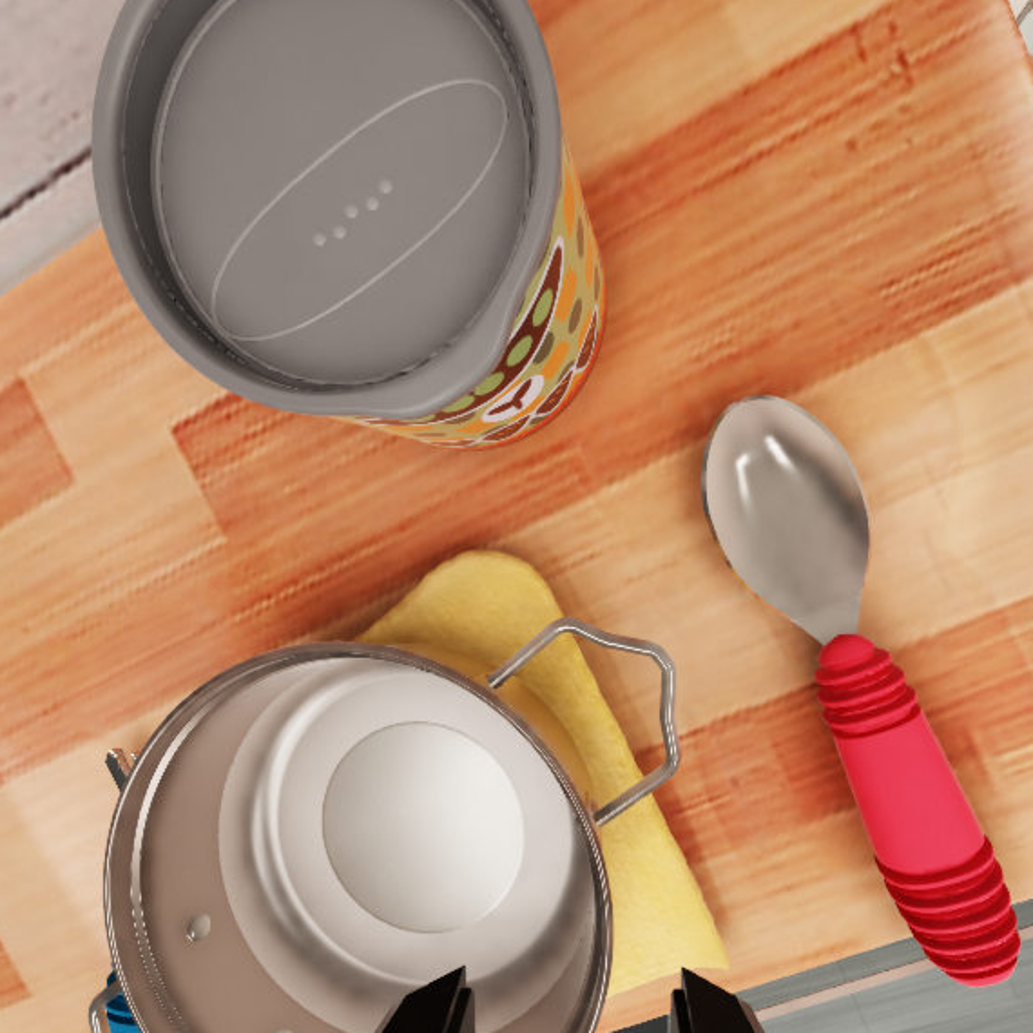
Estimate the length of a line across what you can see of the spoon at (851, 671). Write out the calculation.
Physical size ≈ 13.7 cm
Edge pixels: (742, 398), (978, 987)
Apparent size = √((978 - 742)² + (987 - 398)²) = 635 px
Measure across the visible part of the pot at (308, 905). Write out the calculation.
Physical size ≈ 10.1 cm
Edge pixels: (105, 858), (612, 908)
Apparent size = √((612 - 105)² + (908 - 858)²) = 509 px
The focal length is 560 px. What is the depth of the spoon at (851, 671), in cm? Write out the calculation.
Distance from the camera = focal length × physical size / apparent size = 560 × 13.7 / 635 = 12.1 cm
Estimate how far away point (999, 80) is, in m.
0.116
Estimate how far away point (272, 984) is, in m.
0.130
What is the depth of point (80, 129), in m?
0.122
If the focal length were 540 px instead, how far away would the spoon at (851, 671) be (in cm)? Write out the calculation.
Distance from the camera = focal length × physical size / apparent size = 540 × 13.7 / 635 = 11.7 cm
